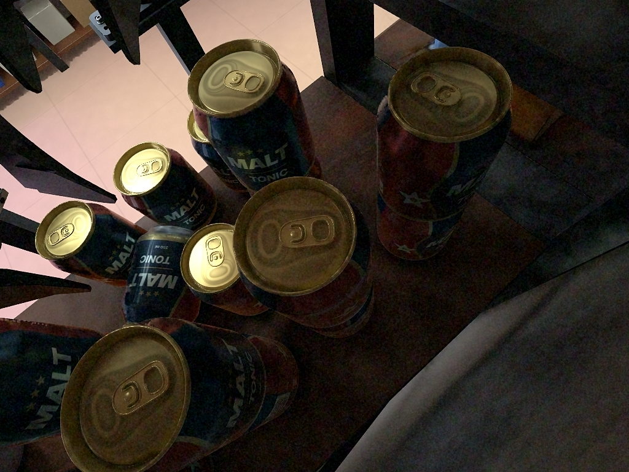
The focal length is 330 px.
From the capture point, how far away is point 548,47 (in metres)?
0.179

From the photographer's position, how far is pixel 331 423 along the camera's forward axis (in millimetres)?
268

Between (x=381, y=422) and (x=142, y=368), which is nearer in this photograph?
(x=142, y=368)

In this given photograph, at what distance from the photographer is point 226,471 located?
0.883ft

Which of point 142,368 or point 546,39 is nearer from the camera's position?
point 142,368

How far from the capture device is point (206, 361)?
5.37 inches

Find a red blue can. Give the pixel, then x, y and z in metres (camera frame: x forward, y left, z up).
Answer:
[89, 243], at (0.270, 0.186, -0.006)

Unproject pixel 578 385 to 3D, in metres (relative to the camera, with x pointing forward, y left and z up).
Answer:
(0.134, -0.109, -0.061)

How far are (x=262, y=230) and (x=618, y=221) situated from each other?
9.32 inches

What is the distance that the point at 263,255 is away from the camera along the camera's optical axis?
5.54 inches

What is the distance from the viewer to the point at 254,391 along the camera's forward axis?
173mm

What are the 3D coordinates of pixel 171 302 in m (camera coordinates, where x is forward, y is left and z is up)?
(0.272, 0.120, -0.055)

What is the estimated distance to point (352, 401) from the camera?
271 millimetres

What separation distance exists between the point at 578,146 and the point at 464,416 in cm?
28.2

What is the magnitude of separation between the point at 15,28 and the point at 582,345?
0.450 m

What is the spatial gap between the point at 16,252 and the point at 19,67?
195.6cm

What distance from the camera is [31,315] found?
0.356m

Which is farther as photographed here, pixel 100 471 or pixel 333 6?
pixel 333 6
